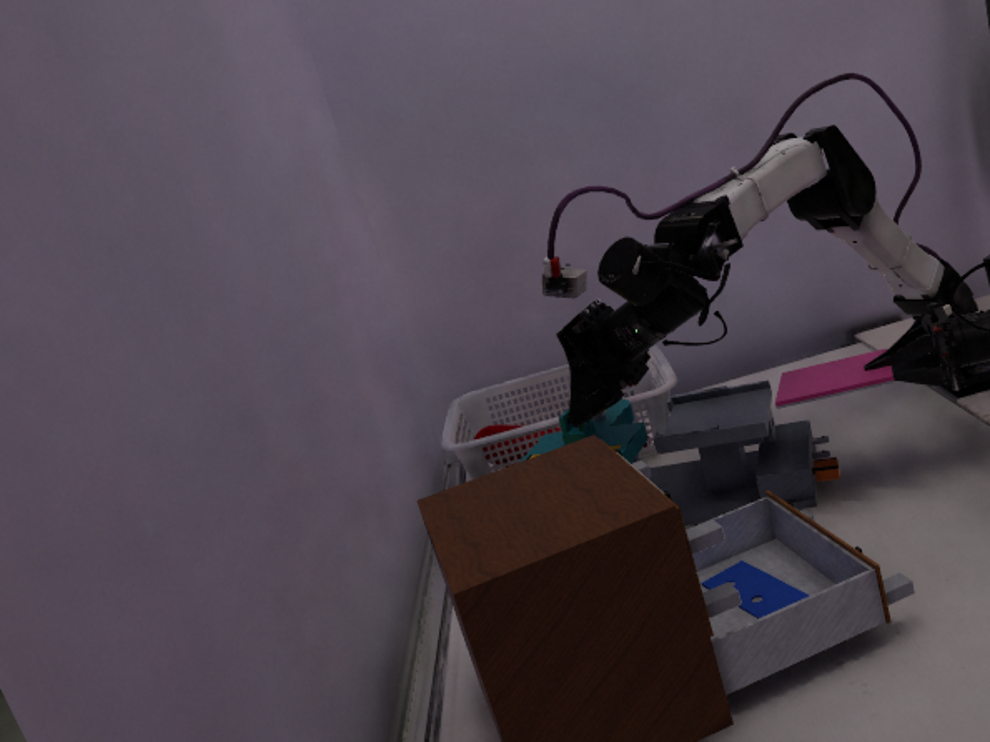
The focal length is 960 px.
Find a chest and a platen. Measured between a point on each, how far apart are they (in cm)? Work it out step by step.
Chest: pixel (601, 616), depth ≈ 74.8 cm
Platen: pixel (812, 385), depth ≈ 109.7 cm
Gap in the image plane ≈ 28.8 cm
Depth gap = 109.7 − 74.8 = 34.9 cm
Straight-line distance = √(gap in the image plane² + depth gap²) = √(28.8² + 34.9²) = 45.2 cm
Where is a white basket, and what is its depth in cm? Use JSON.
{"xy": [458, 425], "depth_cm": 149.4}
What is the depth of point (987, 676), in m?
0.78
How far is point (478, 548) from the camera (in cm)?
77.1
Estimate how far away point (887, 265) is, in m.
1.28
